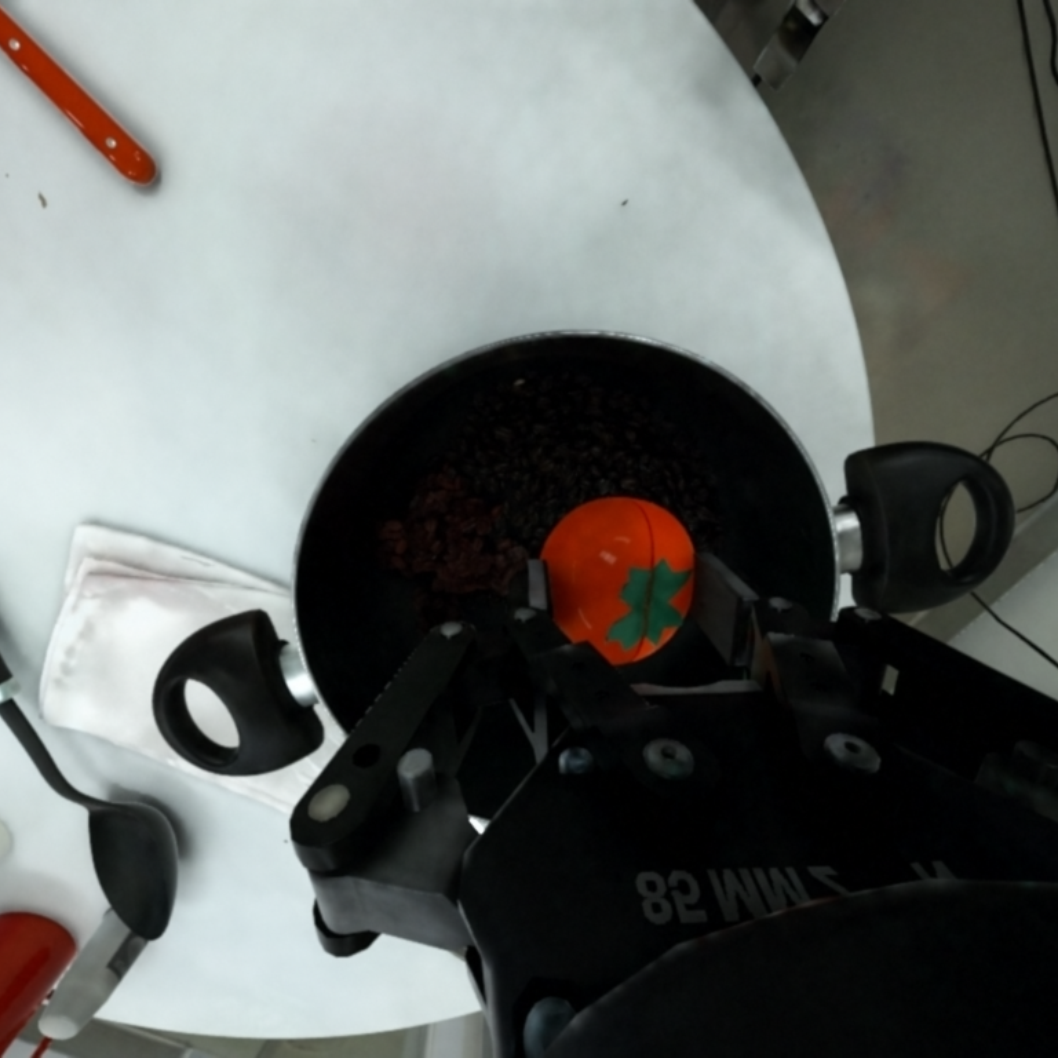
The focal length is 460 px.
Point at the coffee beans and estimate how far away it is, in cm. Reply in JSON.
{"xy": [478, 407], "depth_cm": 26.6}
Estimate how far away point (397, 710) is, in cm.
8.6
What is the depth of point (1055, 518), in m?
1.07
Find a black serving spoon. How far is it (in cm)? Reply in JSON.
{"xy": [148, 858], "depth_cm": 36.4}
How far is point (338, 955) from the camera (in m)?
0.07
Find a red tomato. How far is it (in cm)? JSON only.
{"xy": [672, 544], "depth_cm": 14.6}
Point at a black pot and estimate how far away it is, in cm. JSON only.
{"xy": [343, 653], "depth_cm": 23.9}
